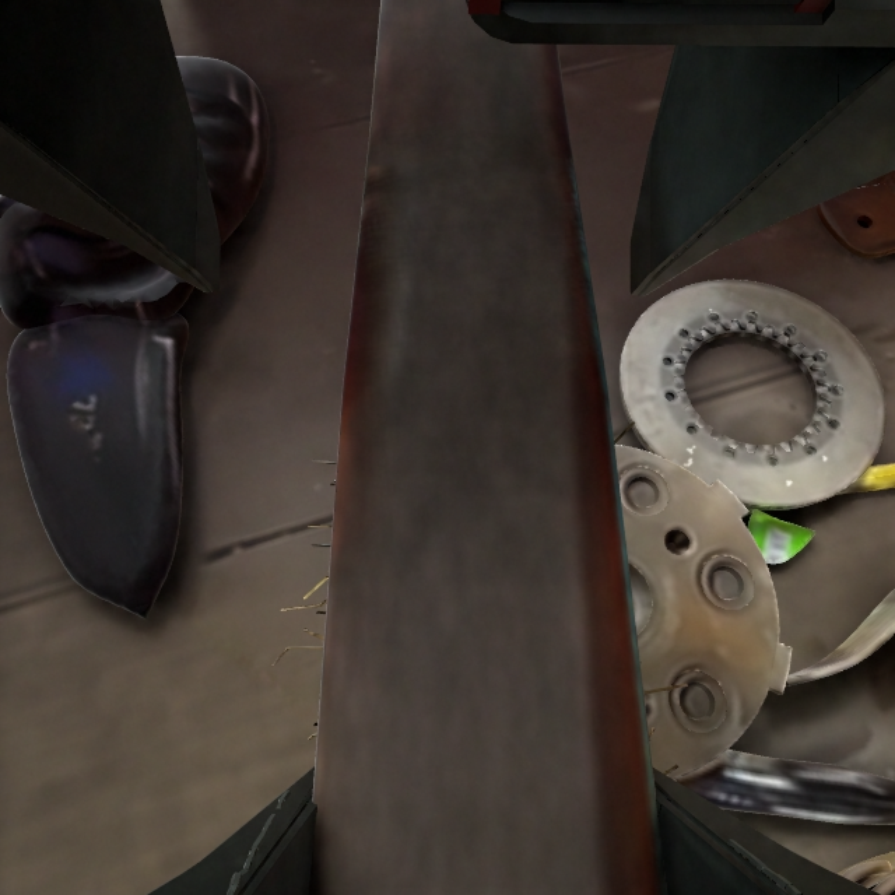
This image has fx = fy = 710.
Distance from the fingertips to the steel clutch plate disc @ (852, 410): two hundred fifty-six millimetres.
